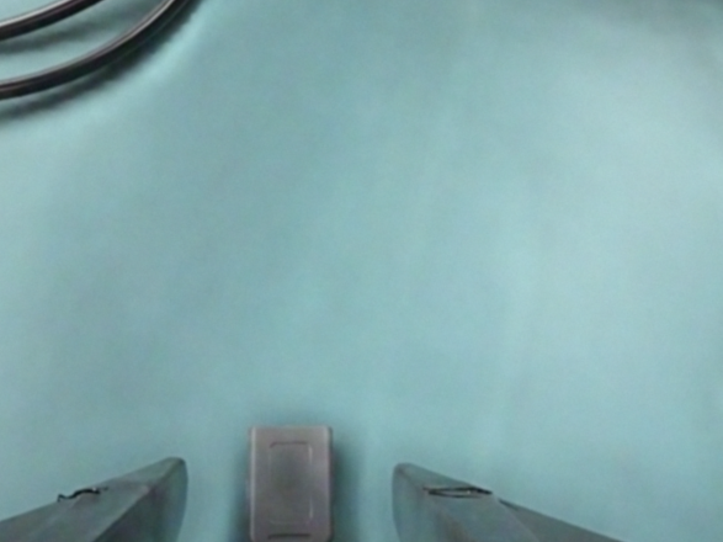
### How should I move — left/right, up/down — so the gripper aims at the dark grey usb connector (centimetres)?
0.3 cm to the left and 0.7 cm down.

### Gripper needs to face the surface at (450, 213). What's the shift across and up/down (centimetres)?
3.9 cm to the right and 3.2 cm up.

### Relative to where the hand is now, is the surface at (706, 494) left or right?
Right.

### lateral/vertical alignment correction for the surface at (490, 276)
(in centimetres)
4.7 cm to the right and 2.1 cm up.

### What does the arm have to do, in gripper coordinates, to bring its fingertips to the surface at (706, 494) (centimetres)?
8.8 cm to the right, 1.5 cm down and 1.6 cm forward.

